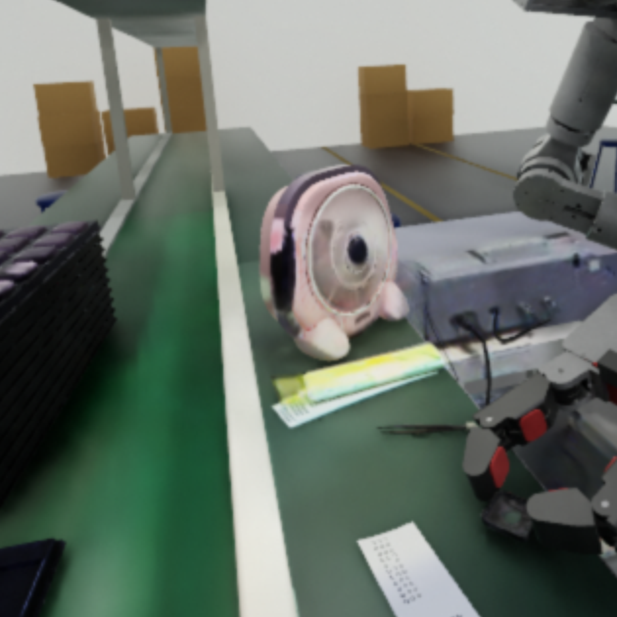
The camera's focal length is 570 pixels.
How far away from the viewer does the spot at (4, 273) sit? (in cm) Just the number.
78.2
How far away from the viewer does the white label sheet at (408, 561) sit? (in cm) Just the number.
57.1
How far away from the viewer does the pink desk fan at (328, 294) sit? (in cm) Just the number.
89.4
How far away from the viewer does the spot at (155, 284) sit? (in cm) Just the number.
130.7
